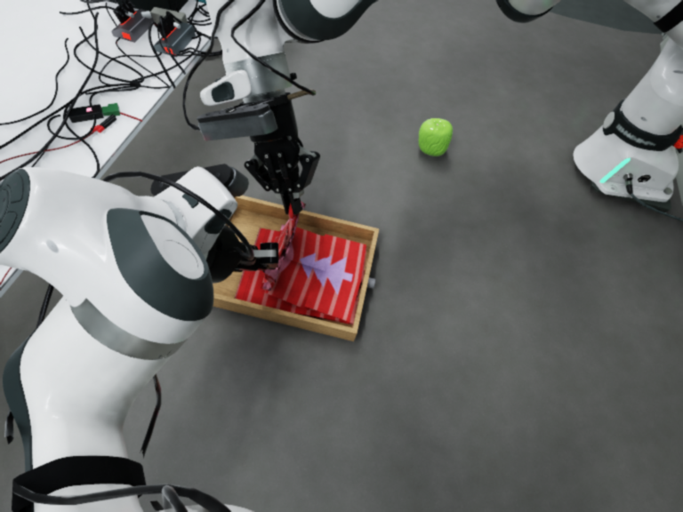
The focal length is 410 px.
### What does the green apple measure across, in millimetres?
69

